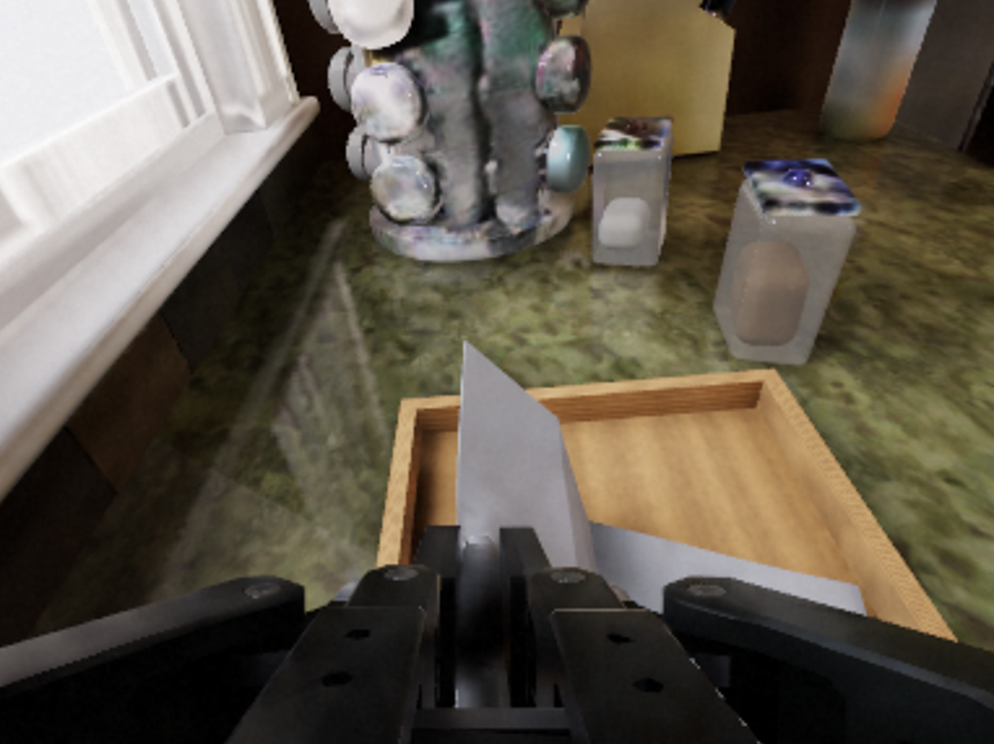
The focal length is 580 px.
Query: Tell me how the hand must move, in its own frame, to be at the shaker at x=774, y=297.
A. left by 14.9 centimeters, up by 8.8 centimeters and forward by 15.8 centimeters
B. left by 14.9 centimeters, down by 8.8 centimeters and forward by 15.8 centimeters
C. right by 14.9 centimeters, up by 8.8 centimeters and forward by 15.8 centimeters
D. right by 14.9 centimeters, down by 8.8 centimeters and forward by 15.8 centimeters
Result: C
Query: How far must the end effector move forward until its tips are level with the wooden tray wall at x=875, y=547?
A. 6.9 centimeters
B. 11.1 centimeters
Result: A
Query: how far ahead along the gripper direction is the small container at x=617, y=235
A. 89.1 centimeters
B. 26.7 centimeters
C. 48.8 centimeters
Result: B
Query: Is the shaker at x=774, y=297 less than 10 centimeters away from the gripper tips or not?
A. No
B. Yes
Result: A
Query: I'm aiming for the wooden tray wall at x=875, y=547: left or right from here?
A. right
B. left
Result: A
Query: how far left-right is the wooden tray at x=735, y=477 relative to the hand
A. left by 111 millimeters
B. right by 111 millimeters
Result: B
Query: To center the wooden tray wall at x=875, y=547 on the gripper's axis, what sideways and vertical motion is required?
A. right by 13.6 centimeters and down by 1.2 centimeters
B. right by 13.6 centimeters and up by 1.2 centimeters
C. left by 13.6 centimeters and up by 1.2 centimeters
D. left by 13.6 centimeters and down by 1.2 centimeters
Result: A
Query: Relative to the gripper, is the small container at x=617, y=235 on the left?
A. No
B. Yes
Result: A
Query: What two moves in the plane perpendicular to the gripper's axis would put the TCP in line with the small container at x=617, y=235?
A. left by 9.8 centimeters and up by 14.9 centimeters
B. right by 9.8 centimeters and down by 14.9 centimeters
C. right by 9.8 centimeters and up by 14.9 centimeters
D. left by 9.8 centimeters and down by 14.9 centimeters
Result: C
